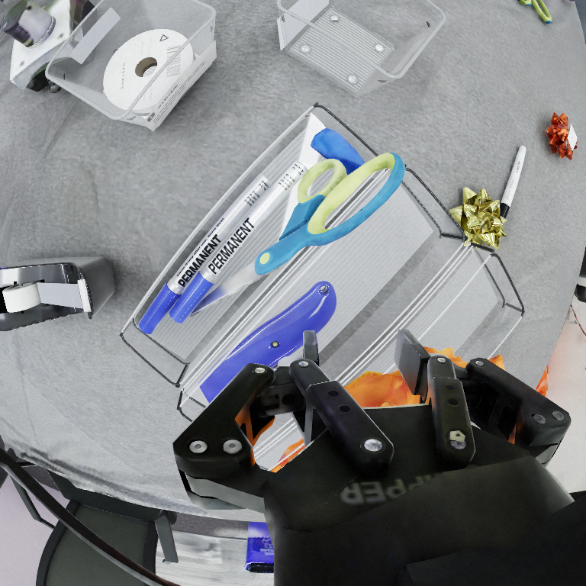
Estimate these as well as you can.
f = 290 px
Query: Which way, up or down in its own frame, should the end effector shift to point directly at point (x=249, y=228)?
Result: In the gripper's own frame, pointing straight at point (x=249, y=228) requires the gripper to move up.
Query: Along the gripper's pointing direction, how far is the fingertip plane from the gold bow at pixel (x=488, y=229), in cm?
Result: Something like 10.8 cm.
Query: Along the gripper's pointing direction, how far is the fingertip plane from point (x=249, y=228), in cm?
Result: Something like 6.7 cm.
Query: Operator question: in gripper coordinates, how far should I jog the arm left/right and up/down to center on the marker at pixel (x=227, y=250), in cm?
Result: Go 9.1 cm to the left and 4.7 cm up.
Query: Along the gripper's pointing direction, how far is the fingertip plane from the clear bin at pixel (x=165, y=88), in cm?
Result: Something like 2.9 cm.
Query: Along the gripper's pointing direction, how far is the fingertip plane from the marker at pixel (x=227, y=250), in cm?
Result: Something like 6.4 cm.
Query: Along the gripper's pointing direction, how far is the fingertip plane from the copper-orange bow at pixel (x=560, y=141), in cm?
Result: Something like 12.1 cm.
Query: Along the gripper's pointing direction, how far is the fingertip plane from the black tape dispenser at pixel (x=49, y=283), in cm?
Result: Something like 1.4 cm.
